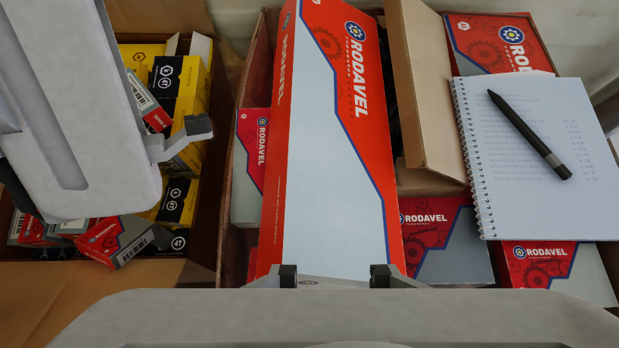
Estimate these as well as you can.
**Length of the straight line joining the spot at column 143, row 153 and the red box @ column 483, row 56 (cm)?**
42 cm

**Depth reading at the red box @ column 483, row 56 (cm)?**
43 cm

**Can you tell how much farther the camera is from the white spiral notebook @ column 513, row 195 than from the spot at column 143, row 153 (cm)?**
11 cm

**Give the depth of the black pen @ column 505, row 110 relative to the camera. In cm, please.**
37 cm

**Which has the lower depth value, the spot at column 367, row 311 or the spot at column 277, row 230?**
the spot at column 367, row 311

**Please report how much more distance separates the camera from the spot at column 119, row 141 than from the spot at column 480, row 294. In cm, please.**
9 cm

